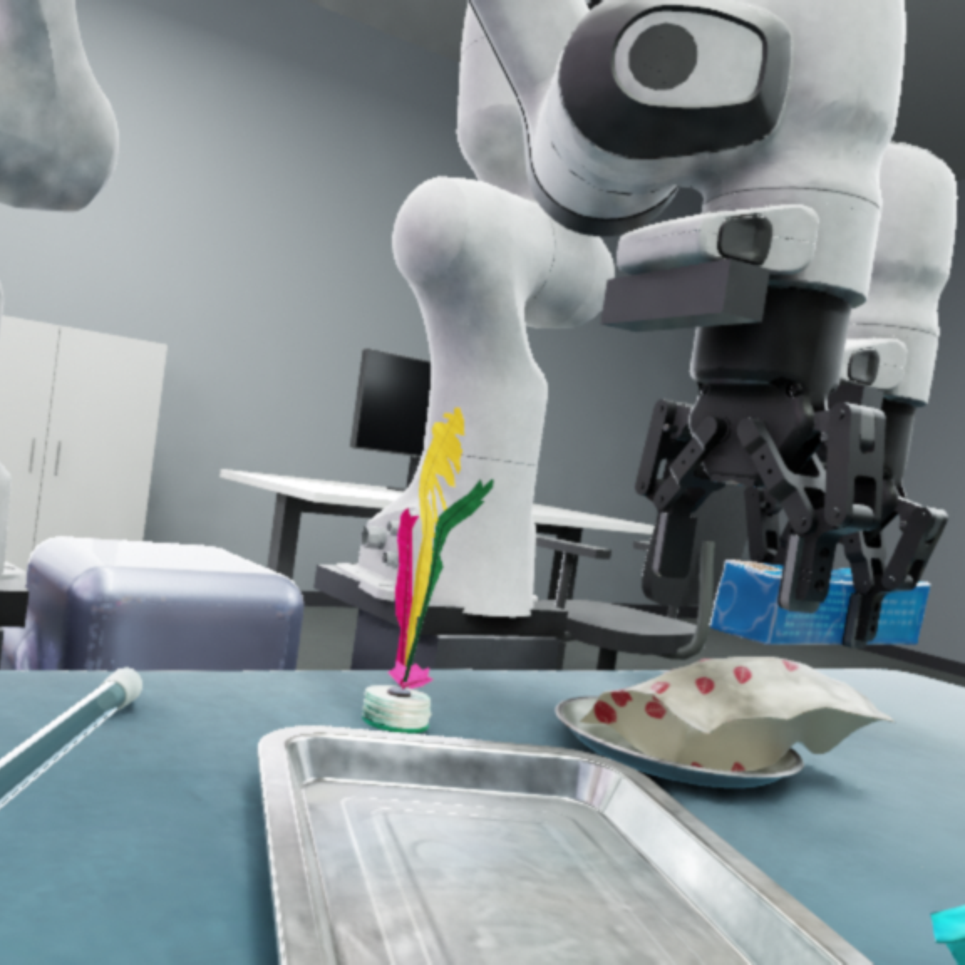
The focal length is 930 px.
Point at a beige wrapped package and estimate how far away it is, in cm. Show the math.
Location: (794, 699)
Edges: (584, 722), (874, 706)
Span in pixels = √((874 - 584)² + (722 - 706)²) = 290 px
True span ≈ 15.6 cm
Depth = focal length × true span / span in pixels = 930 × 15.6 / 290 = 50.0 cm
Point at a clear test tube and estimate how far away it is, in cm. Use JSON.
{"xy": [2, 781], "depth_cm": 34.4}
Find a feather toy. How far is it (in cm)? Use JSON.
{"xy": [387, 712], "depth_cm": 51.2}
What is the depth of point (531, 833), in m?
0.390
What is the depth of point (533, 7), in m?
0.576
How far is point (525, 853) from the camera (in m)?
0.369
